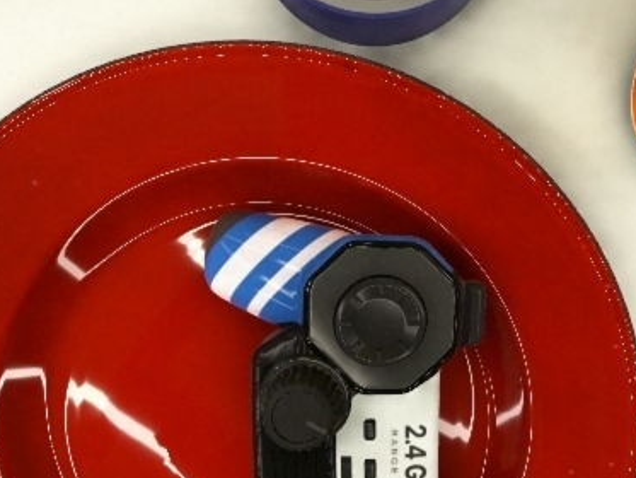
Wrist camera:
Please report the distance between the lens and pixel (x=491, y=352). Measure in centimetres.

About 16.6 cm.

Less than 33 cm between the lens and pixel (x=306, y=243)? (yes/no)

Yes.

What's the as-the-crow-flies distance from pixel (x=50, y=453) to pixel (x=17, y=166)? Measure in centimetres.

About 10.6 cm.

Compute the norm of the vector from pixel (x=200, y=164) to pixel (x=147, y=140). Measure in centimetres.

About 1.7 cm.

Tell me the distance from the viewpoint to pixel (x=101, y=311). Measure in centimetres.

About 18.5 cm.

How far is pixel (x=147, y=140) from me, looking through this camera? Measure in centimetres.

About 16.6 cm.

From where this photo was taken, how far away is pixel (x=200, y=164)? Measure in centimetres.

About 16.8 cm.

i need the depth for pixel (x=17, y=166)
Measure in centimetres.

About 16.7 cm.

